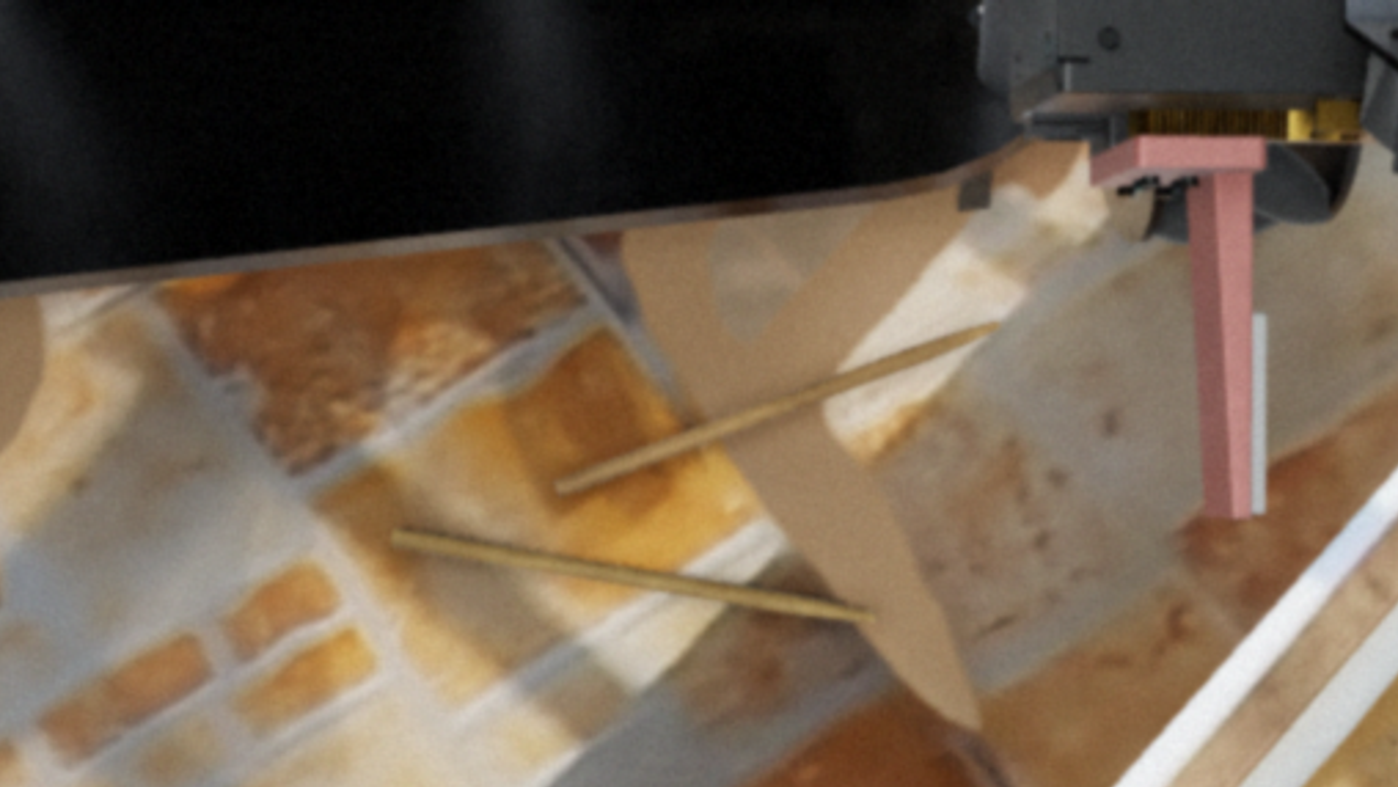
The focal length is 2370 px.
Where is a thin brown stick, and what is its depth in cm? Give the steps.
Position in the image: (626, 579)
Endpoints: (390, 537), (874, 617)
Size in the image = √((874 - 390)² + (617 - 537)²) = 491 px
Physical size ≈ 16.8 cm
Distance = focal length · physical size / size in the image = 2370 · 16.8 / 491 = 81.1 cm
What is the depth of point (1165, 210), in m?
0.779
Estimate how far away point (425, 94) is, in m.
0.746
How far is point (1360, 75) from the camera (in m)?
0.466
